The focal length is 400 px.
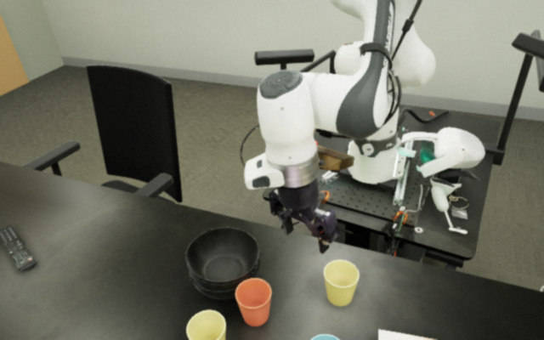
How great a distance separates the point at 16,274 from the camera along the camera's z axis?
1040 mm

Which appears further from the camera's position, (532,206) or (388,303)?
(532,206)

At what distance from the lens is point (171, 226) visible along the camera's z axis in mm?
1158

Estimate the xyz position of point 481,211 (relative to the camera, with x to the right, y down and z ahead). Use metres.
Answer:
(0.579, 0.114, 1.109)

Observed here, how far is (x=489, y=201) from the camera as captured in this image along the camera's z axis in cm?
227.3

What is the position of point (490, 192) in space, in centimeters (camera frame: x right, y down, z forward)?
(126.6, 13.1, 233.3)

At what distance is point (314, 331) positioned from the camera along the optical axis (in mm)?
865

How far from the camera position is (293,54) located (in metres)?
1.156

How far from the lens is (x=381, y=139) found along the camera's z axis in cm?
110.2

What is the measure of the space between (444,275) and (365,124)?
545mm

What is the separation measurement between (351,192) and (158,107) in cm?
79.3

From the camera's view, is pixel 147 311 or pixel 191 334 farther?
pixel 147 311

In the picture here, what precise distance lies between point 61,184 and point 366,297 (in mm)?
1051

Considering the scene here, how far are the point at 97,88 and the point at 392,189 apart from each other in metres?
1.227

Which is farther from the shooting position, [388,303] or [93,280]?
[93,280]

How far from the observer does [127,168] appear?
1785 mm

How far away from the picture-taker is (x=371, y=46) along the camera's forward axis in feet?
2.067
